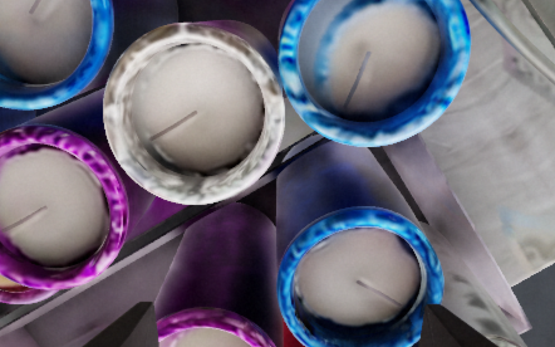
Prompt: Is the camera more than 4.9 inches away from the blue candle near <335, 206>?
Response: yes

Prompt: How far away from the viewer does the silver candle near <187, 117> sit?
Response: 6.3 inches

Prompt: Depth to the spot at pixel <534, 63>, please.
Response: 6.2 inches

